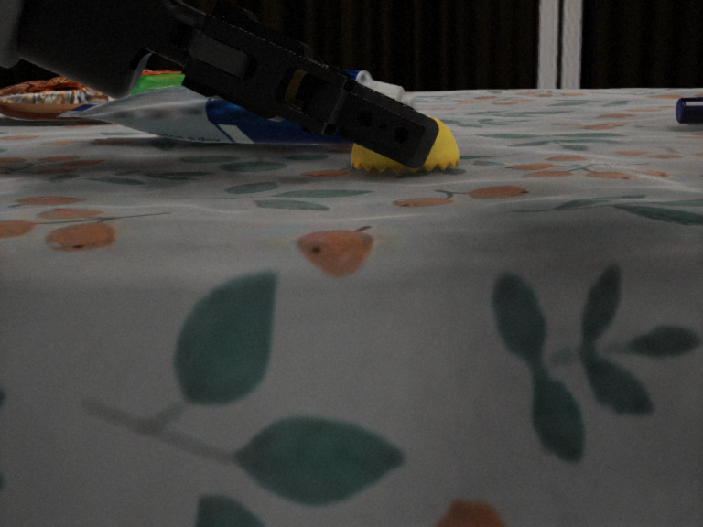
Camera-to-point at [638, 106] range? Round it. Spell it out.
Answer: Thirty-four inches
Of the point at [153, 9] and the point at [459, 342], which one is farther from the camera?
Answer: The point at [153, 9]
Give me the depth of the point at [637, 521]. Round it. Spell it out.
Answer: Fourteen inches
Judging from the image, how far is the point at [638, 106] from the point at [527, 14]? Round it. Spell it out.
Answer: Twenty-one inches
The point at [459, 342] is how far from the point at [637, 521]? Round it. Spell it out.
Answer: Three inches
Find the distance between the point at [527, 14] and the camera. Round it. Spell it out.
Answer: Fifty-three inches
